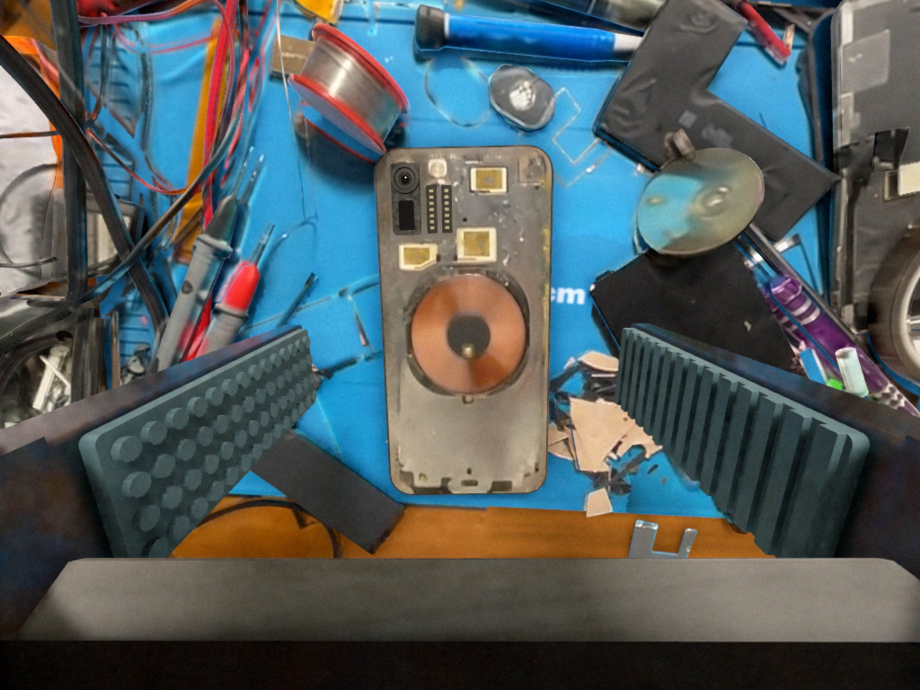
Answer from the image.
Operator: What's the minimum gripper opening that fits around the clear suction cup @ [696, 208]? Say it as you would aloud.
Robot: Forty-one millimetres.
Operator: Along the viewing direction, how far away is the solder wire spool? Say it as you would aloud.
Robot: One hundred nineteen millimetres.
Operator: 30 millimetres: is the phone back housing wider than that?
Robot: Yes.
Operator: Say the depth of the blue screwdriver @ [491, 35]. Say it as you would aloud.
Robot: One hundred thirty-five millimetres.
